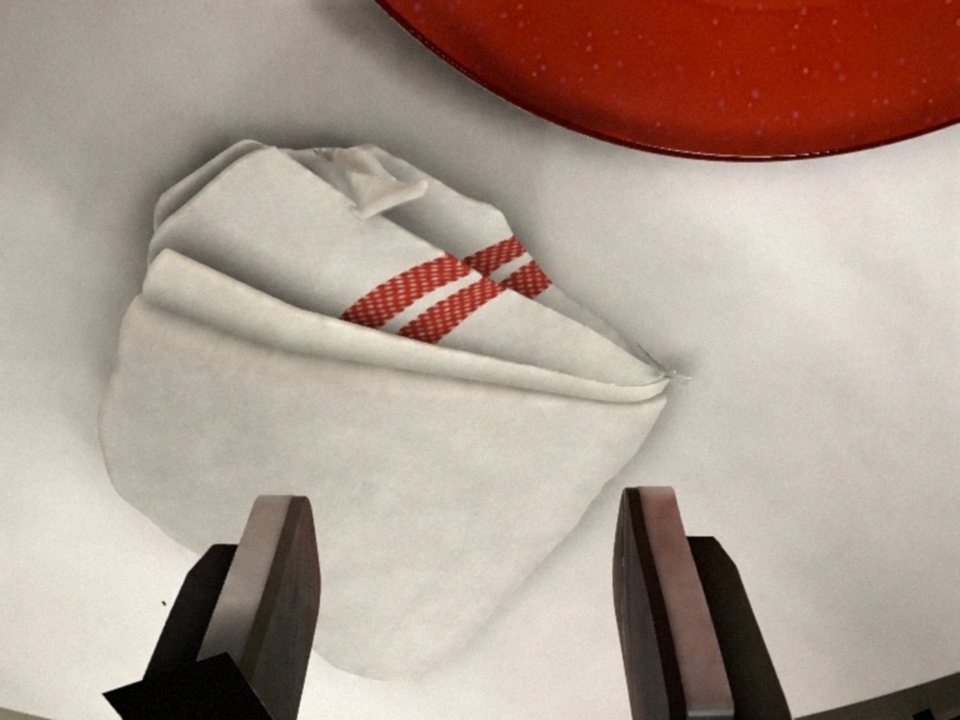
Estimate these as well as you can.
Is the spot at 158,211 on the left or right of the gripper as seen in the photo?
A: right
B: left
=> B
Is the white cloth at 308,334 left or right of the gripper, and by how much?
A: 4 cm right
B: 4 cm left
=> B
remaining fingertip advance to the white cloth?
A: 11 cm
B: 32 cm
C: 19 cm
=> A
distance from fingertips to the spot at 941,13?
A: 52 cm
B: 17 cm
C: 30 cm
D: 92 cm
=> B
gripper axis vs the spot at 275,124: inside 3 cm?
A: Yes
B: No
=> B
fingertips to the spot at 275,124, forward component along the gripper's axis only?
A: 8 cm
B: 15 cm
=> B
